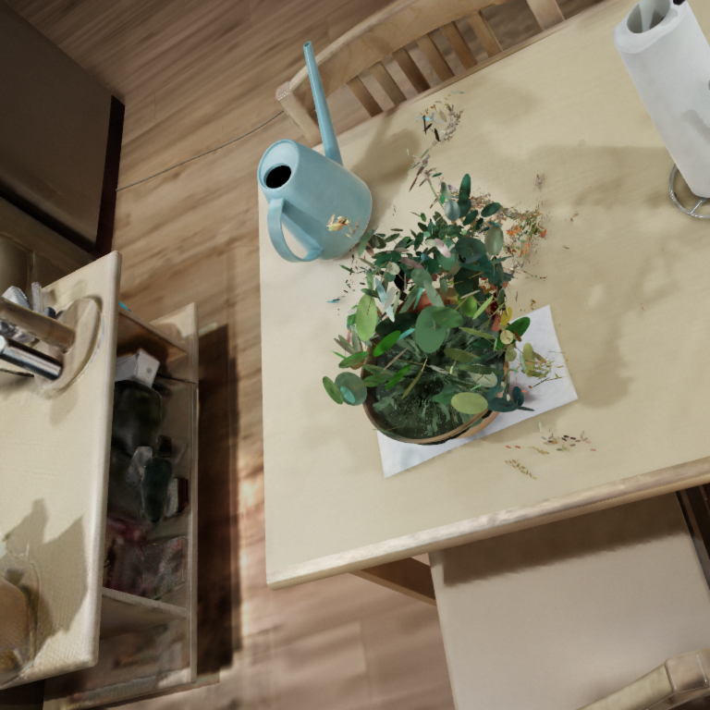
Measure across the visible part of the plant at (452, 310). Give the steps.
Physical size ≈ 33.1 cm
Opposite edges: (419, 444), (482, 195)
Size in the image = √((482 - 419)² + (444 - 195)²) = 257 px
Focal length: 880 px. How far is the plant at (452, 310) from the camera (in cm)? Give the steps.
Distance from the camera = focal length × physical size / size in the image = 880 × 33.1 / 257 = 113.3 cm
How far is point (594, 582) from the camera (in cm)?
126.6
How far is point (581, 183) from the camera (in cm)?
120.5
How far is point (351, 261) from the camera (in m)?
1.380
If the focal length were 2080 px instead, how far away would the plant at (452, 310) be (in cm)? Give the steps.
Distance from the camera = focal length × physical size / size in the image = 2080 × 33.1 / 257 = 267.9 cm
